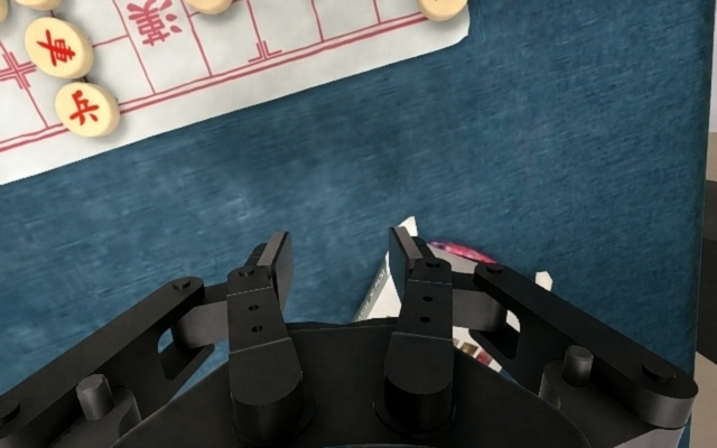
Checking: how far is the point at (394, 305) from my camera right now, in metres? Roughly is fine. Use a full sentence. The depth of the point at (394, 305) is 0.20m.
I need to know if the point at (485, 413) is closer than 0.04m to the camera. No
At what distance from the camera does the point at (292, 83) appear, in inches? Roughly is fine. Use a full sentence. The estimated depth of the point at (292, 83) from the camera is 7in.
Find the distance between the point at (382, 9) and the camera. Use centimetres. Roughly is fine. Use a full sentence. From the lens, the point at (382, 9) is about 17cm away.
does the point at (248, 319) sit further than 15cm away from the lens No
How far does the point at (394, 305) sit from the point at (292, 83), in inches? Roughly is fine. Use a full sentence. The Euclidean distance from the point at (292, 83) to the point at (394, 305) measures 5in.
